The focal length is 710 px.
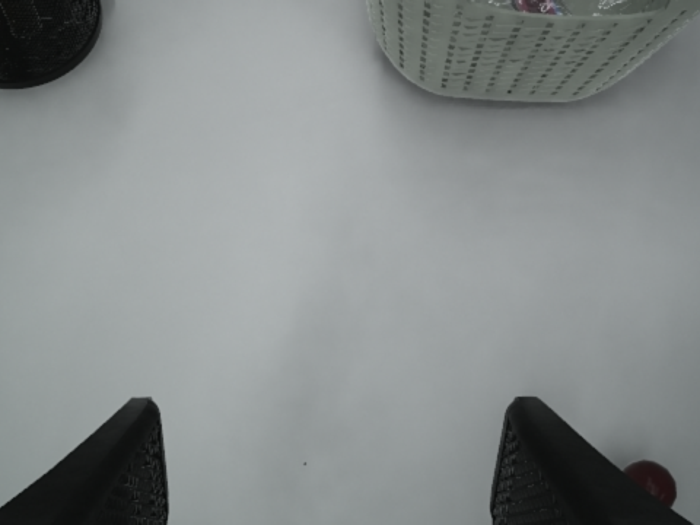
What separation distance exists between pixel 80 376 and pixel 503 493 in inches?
9.26

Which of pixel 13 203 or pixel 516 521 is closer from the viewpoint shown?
pixel 516 521

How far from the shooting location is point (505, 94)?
0.34 meters

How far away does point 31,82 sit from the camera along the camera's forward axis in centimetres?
34.3

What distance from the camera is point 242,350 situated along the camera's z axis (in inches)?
12.15

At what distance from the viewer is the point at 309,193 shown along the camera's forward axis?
0.34 metres

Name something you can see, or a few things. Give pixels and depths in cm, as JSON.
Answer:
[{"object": "pale green basket", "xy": [554, 56], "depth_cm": 30.2}]

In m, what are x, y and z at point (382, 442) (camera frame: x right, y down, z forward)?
(0.014, 0.076, 0.298)

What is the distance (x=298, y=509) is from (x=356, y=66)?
0.22 meters

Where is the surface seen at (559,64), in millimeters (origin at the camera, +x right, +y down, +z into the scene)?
(92, -87, 309)

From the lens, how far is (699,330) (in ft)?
1.06

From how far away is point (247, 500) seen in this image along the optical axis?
0.943ft

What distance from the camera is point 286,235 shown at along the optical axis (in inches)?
12.93

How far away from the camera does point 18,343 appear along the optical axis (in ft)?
1.00

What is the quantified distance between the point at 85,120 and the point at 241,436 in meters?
0.17

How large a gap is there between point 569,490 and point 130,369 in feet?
0.82

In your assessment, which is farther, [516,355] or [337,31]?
[337,31]

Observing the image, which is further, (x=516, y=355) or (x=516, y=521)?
(x=516, y=355)
